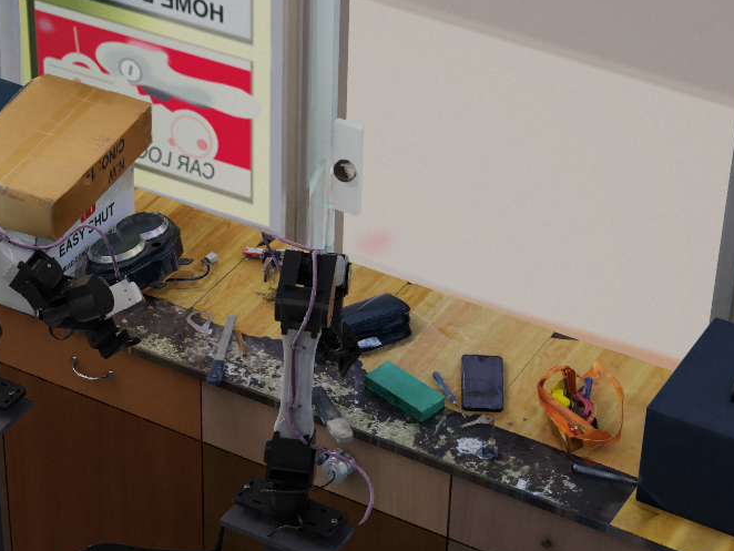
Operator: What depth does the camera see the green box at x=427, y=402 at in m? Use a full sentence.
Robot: The depth at the green box at x=427, y=402 is 4.31m.
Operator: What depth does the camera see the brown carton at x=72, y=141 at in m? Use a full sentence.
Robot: The depth at the brown carton at x=72, y=141 is 4.51m.
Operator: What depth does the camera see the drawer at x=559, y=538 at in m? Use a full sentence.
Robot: The depth at the drawer at x=559, y=538 is 4.18m.
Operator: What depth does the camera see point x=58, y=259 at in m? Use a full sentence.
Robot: The depth at point x=58, y=259 is 4.54m.
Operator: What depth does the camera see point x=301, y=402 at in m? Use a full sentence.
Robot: The depth at point x=301, y=402 is 3.94m.
